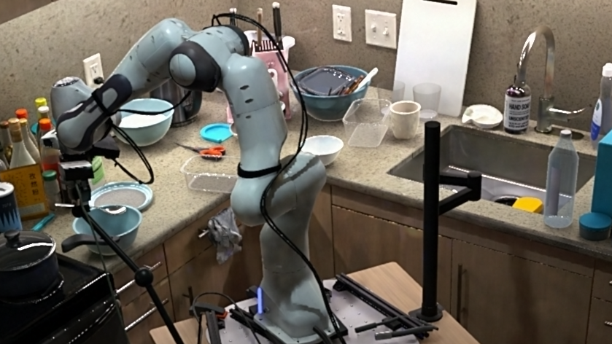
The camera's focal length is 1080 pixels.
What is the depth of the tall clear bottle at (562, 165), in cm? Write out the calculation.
Real size ≈ 26.4 cm
Edges: (556, 227), (566, 129)
Apparent size = √((566 - 556)² + (227 - 129)²) = 99 px
Distance from the camera = focal length × real size / apparent size = 1080 × 26.4 / 99 = 288.0 cm
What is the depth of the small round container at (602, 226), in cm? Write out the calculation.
Real size ≈ 7.8 cm
Edges: (579, 227), (611, 227)
Apparent size = 611 - 579 = 32 px
Distance from the camera = focal length × real size / apparent size = 1080 × 7.8 / 32 = 263.2 cm
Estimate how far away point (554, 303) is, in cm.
291.4
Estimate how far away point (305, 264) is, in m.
2.497
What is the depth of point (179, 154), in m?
3.343
